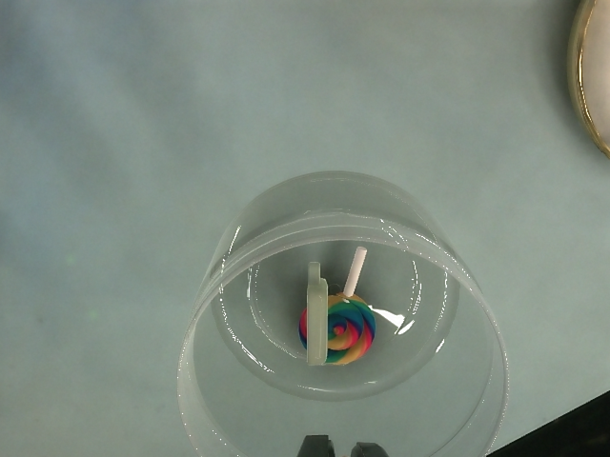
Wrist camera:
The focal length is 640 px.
Check whether the distance from the camera to the rainbow swirl lollipop @ [344, 338] exceeds 10 cm. Reply YES or NO. Answer: YES
Depth to point [595, 93], please. Answer: About 19.3 cm.
I'd like the distance from the camera to point [532, 313]. Answer: Roughly 21.7 cm.
Could you estimate how far the ice lolly @ [321, 347] is from the camera? Answer: Depth: 19.5 cm.
Of point [127, 379] and point [558, 9], which sits deeper in the scene? Answer: Point [127, 379] is farther.
Tell me the distance from the viewpoint to point [51, 272]. Answer: It's about 21.5 cm away.
